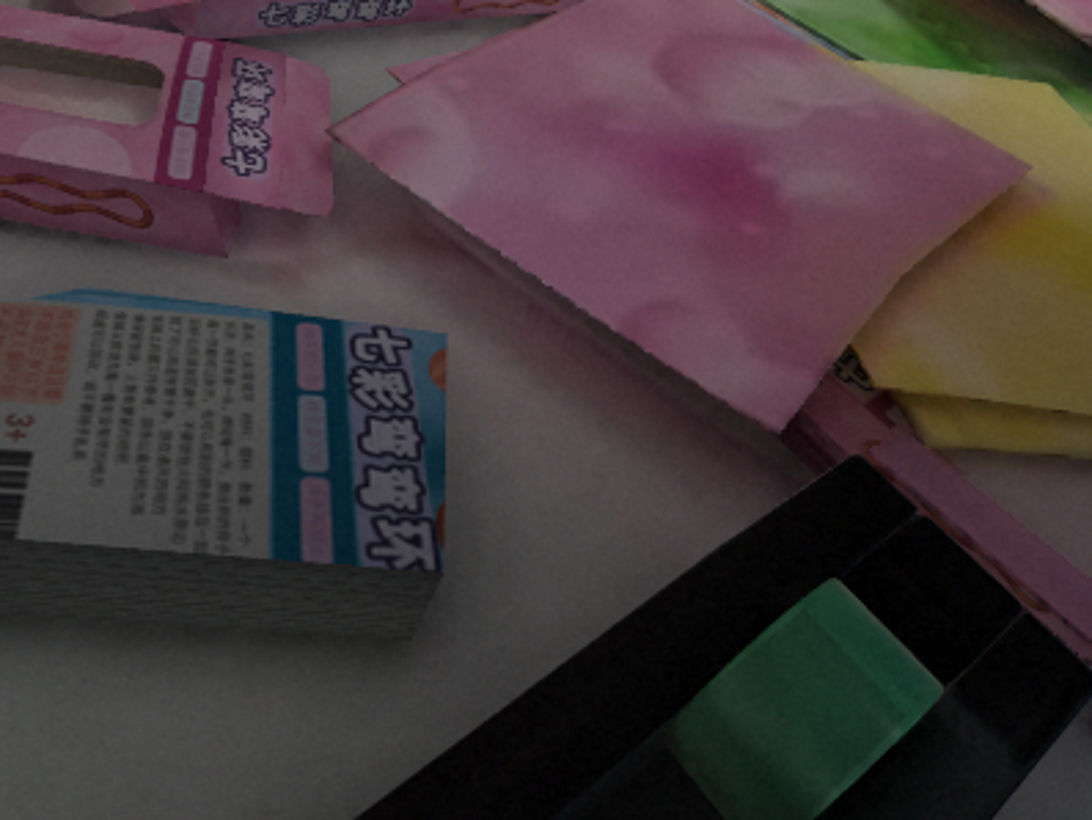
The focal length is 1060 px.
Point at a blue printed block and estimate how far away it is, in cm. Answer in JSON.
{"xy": [320, 463], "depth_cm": 21.7}
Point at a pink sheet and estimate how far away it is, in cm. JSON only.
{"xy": [683, 177], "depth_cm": 32.4}
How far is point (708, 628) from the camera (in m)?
0.17
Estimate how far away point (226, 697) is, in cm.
20.5
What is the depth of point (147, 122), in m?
0.30
